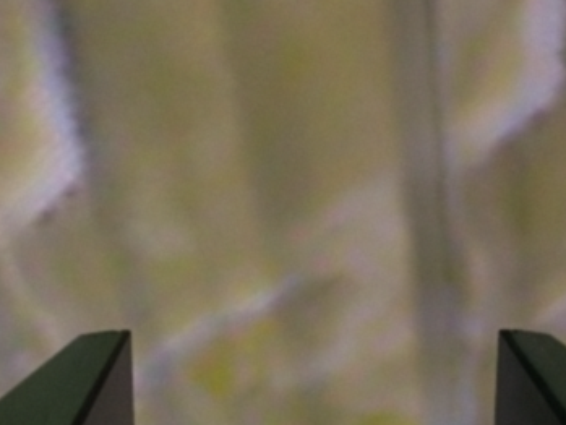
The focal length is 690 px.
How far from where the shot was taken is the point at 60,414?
0.079 metres

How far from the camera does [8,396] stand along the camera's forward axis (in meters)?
0.084

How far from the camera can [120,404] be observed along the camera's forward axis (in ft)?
0.311

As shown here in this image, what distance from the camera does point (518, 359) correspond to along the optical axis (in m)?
0.092

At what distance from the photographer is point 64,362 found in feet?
0.299
